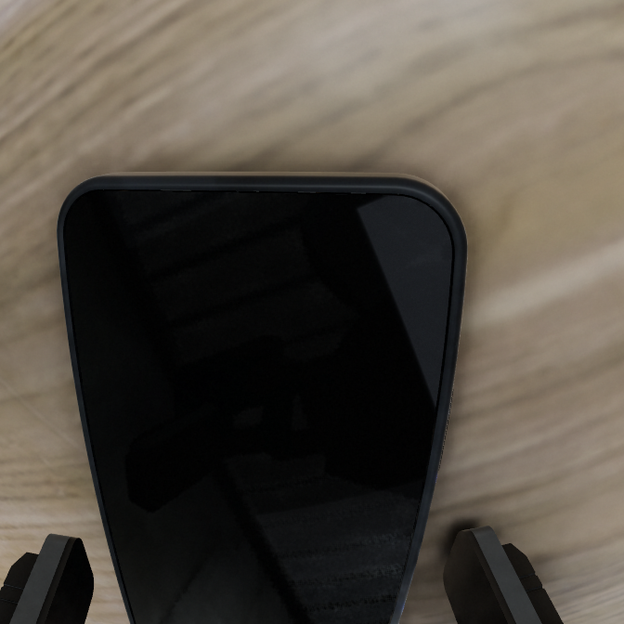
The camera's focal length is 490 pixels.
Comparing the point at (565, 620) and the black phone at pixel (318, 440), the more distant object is the point at (565, 620).
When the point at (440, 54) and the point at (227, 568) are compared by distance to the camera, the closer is the point at (440, 54).
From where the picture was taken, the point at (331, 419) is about 92 mm away.
